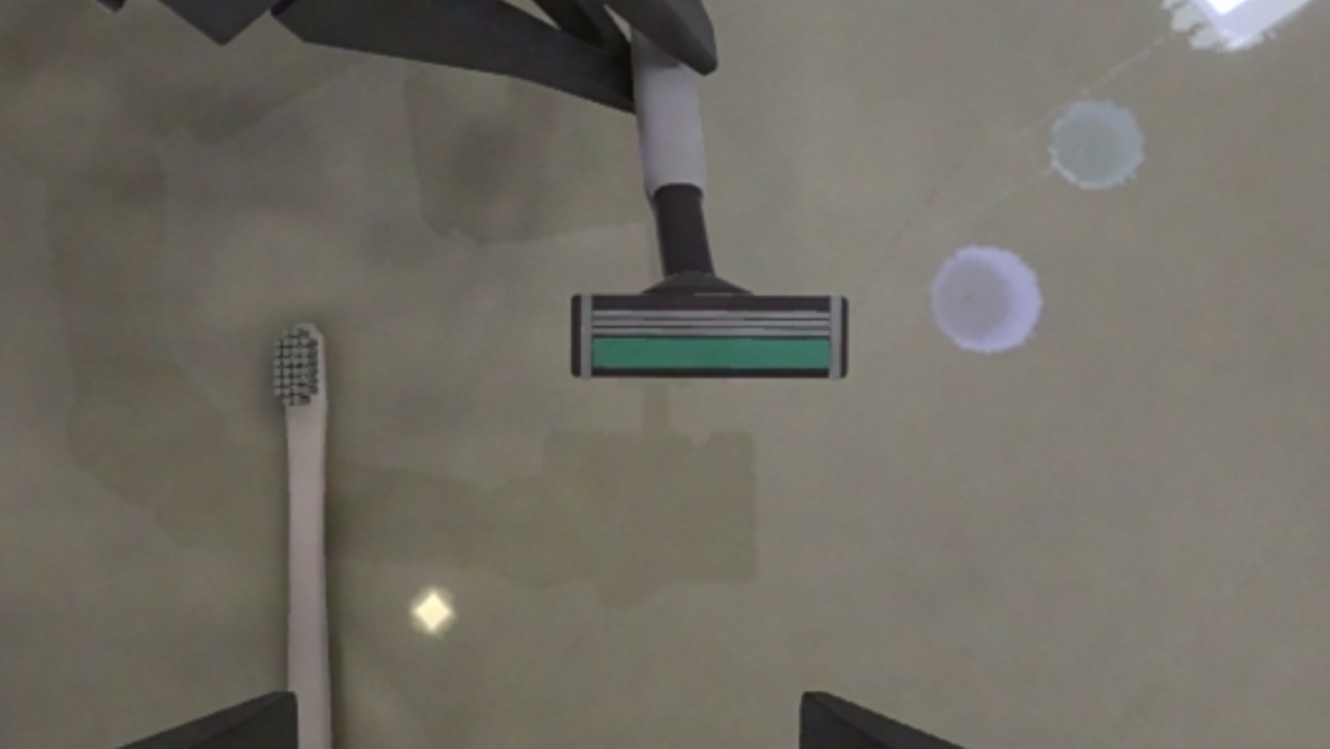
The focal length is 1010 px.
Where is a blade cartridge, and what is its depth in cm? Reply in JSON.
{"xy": [599, 349], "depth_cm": 14.0}
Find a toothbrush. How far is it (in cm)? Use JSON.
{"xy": [294, 351], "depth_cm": 26.1}
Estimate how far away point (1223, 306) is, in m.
0.258
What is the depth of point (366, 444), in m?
0.271
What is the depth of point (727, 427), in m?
0.264
